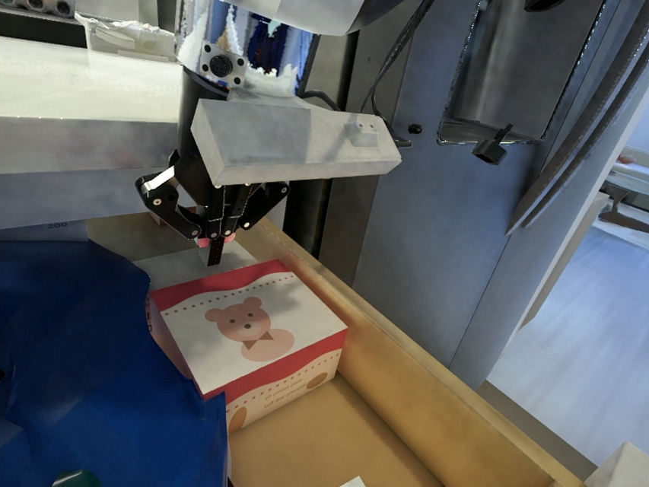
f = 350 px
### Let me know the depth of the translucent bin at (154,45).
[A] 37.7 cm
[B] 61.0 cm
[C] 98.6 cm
B

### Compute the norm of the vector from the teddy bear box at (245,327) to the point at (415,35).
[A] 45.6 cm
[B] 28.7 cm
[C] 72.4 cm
B

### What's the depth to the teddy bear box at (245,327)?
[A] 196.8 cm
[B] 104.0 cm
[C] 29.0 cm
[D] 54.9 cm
C

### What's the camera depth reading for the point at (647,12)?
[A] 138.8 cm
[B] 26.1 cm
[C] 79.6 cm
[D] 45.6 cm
D

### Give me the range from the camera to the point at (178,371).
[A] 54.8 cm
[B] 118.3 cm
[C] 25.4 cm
C

